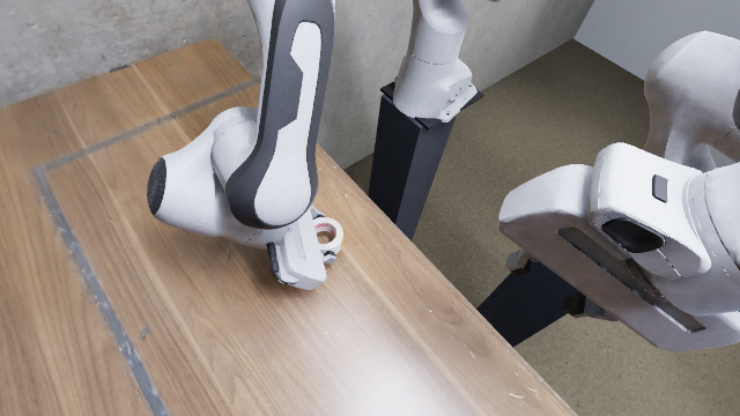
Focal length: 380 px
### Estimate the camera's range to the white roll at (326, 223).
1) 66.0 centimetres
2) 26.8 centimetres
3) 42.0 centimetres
1

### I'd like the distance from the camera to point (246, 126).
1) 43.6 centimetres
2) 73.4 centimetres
1

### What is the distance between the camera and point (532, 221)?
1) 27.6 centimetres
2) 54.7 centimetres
1

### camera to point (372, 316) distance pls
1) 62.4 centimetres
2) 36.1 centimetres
1

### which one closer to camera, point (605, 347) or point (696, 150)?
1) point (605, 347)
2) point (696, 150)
2

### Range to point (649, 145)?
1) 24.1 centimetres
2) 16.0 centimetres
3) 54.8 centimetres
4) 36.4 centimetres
3

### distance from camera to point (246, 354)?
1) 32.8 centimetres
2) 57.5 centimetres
2

